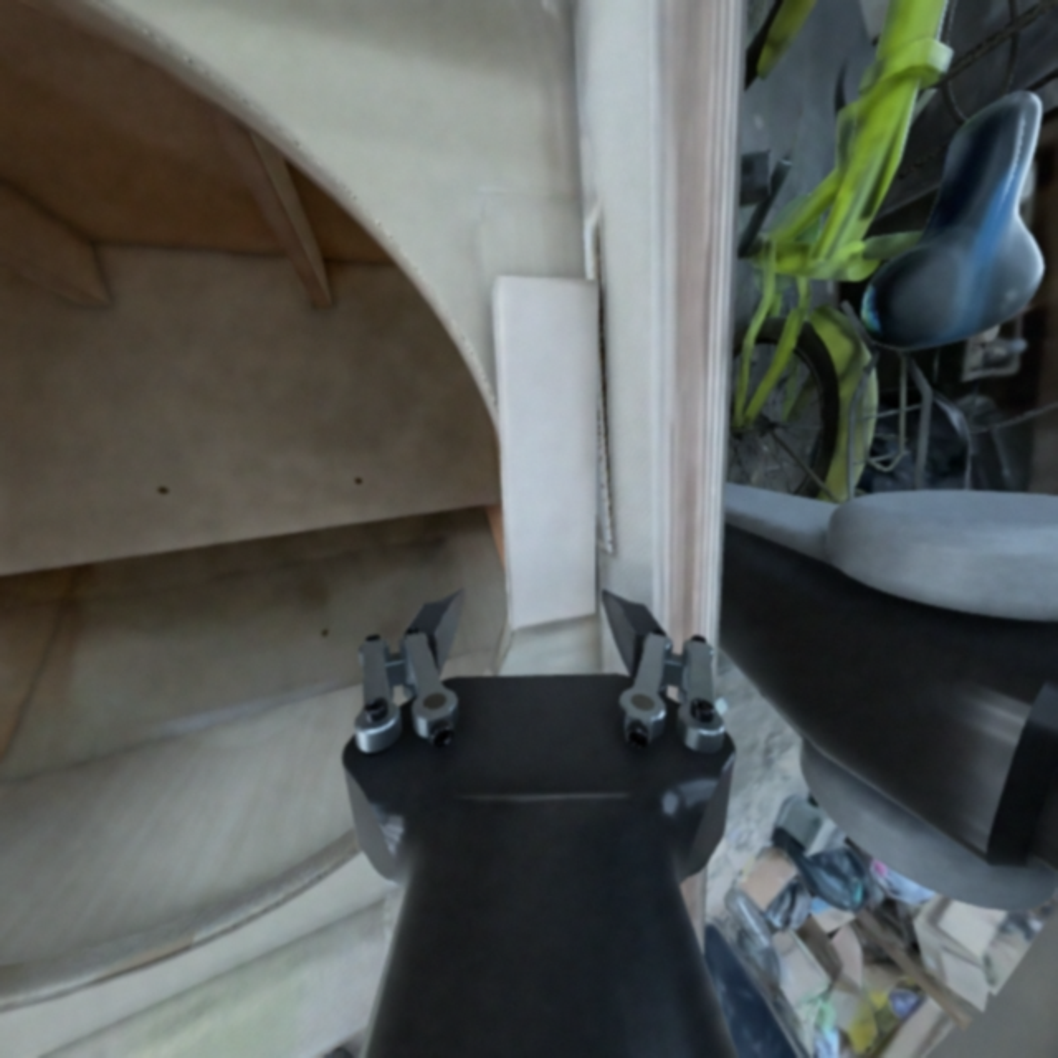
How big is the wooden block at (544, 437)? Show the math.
Real size: about 17.5 cm
Edges: (544, 277), (544, 623)
Apparent size = 623 - 277 = 346 px
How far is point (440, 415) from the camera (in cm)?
45.0
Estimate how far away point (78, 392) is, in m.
0.334
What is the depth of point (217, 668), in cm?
41.8
